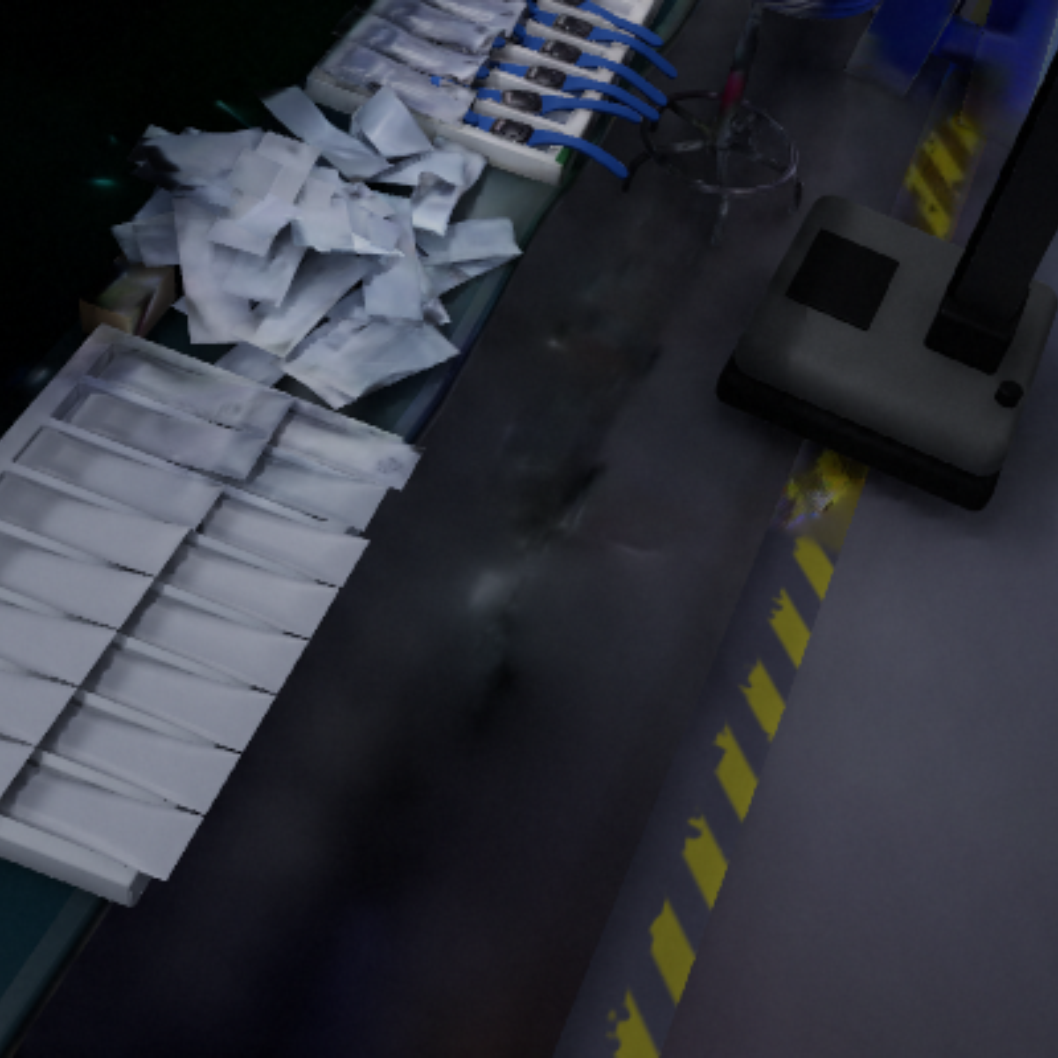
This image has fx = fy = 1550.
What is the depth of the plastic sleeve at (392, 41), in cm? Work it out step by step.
Real size ≈ 18.1 cm
Endpoints: (338, 22), (488, 76)
Apparent size = √((488 - 338)² + (76 - 22)²) = 159 px
Depth = focal length · real size / apparent size = 1550 · 18.1 / 159 = 176.4 cm
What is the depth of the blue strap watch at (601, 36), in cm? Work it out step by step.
Real size ≈ 18.0 cm
Endpoints: (539, 10), (673, 67)
Apparent size = √((673 - 539)² + (67 - 10)²) = 146 px
Depth = focal length · real size / apparent size = 1550 · 18.0 / 146 = 191.1 cm
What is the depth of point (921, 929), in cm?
210.2
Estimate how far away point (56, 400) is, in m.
1.37
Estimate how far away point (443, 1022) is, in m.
1.88
